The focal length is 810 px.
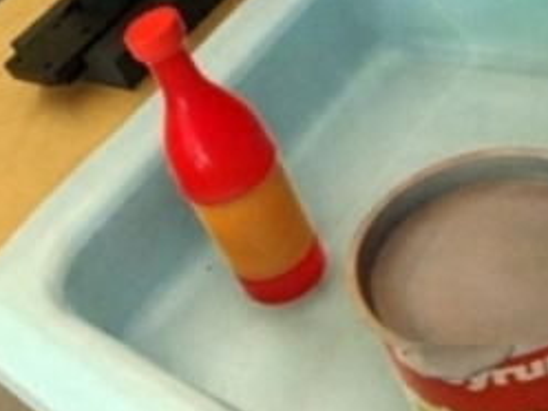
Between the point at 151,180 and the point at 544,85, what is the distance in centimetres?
15.1

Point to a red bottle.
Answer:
(202, 149)

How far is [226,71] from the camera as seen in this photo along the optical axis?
0.30 meters

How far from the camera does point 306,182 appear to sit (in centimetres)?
32.7

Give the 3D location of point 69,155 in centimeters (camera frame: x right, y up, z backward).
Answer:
(-13.6, 3.3, -52.6)

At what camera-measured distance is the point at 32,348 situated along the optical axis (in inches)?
9.16

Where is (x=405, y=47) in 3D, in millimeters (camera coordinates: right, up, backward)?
(56, 68, -363)

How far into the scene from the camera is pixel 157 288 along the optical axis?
30.4 cm

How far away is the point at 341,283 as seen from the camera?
0.926 feet

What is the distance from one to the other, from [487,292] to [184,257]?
0.14 m

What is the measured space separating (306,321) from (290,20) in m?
0.12

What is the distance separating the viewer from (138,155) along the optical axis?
0.28 m

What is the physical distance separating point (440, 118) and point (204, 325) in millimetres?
123

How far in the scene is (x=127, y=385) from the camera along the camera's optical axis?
208mm

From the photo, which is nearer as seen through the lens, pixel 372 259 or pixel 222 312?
pixel 372 259

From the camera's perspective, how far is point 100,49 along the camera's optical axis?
55.5 centimetres

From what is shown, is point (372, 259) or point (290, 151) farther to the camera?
point (290, 151)

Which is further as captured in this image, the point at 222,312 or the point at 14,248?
the point at 222,312
